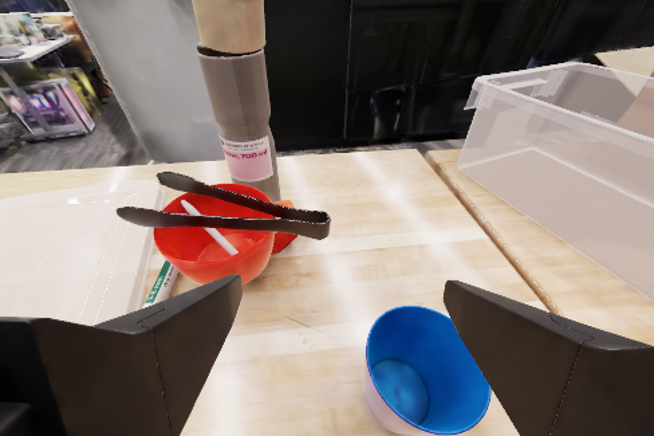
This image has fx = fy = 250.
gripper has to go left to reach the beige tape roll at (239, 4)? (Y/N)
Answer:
Y
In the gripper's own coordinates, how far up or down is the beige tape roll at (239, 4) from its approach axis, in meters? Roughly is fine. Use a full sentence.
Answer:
The up/down move of the end effector in its own frame that lines it up with the beige tape roll at (239, 4) is 0.18 meters up.
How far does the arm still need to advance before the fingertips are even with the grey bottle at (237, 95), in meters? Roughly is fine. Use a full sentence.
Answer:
The along-axis distance from the fingertips to the grey bottle at (237, 95) works out to 0.20 meters.
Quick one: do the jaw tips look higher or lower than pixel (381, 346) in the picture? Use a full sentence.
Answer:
In the picture, the jaw tips appear higher than pixel (381, 346).
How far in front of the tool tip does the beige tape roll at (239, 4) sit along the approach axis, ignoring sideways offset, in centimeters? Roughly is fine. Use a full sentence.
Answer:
In the gripper's forward direction, the gap from the tips to the beige tape roll at (239, 4) measures 16 centimeters.
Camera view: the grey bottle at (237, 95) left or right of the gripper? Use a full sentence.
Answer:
Relative to my fingers, the grey bottle at (237, 95) is on my left.
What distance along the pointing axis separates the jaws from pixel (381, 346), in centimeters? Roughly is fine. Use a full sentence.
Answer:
Only counting the approach direction, pixel (381, 346) is forward of the fingertip plane by 10 centimeters.
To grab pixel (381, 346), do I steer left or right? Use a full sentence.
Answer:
In the photo, pixel (381, 346) is found to the right of the gripper.
